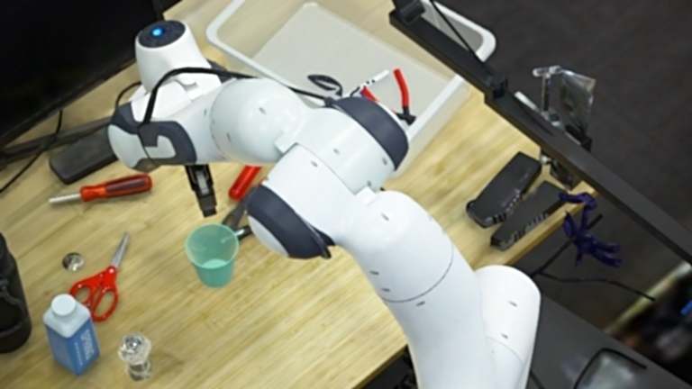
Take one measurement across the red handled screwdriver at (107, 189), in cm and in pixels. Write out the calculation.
True size: about 16.3 cm
Edges: (49, 201), (152, 181)
Apparent size = sqrt((152 - 49)^2 + (201 - 181)^2) = 105 px
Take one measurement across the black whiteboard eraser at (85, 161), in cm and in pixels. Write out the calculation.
True size: about 5.7 cm
Edges: (76, 142), (92, 173)
Apparent size = sqrt((92 - 76)^2 + (173 - 142)^2) = 35 px
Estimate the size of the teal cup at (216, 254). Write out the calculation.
True size: about 9.5 cm
Edges: (202, 226), (229, 280)
Apparent size = sqrt((229 - 202)^2 + (280 - 226)^2) = 60 px
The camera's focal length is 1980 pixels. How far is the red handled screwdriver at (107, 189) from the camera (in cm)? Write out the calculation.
Distance from the camera = focal length * true size / apparent size = 1980 * 16.3 / 105 = 307.4 cm
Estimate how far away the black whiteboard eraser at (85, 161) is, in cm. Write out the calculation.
Distance from the camera = focal length * true size / apparent size = 1980 * 5.7 / 35 = 322.5 cm
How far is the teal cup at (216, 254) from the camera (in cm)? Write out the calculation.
Distance from the camera = focal length * true size / apparent size = 1980 * 9.5 / 60 = 313.5 cm
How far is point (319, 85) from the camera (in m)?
3.22
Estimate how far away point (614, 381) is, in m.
2.95
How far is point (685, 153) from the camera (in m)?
4.07
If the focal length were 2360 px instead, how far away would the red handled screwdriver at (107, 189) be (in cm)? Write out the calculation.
Distance from the camera = focal length * true size / apparent size = 2360 * 16.3 / 105 = 366.4 cm
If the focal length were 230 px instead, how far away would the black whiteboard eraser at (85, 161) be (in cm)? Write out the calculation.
Distance from the camera = focal length * true size / apparent size = 230 * 5.7 / 35 = 37.5 cm
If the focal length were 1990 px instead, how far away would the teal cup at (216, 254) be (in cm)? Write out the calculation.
Distance from the camera = focal length * true size / apparent size = 1990 * 9.5 / 60 = 315.1 cm
